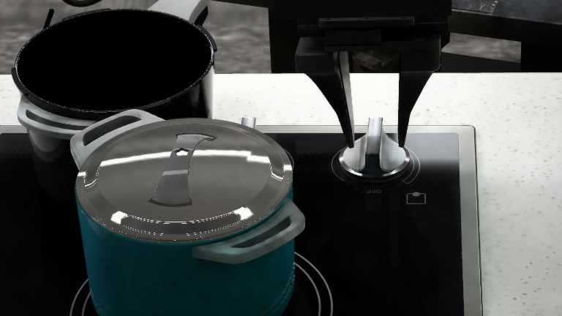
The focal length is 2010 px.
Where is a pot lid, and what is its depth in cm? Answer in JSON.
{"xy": [154, 175], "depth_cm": 103.0}
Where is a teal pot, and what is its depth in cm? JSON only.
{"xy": [118, 271], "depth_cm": 101.7}
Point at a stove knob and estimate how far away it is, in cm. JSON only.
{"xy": [374, 160], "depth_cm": 116.4}
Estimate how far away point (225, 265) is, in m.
1.01
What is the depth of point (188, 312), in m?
1.02
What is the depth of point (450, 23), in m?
1.52
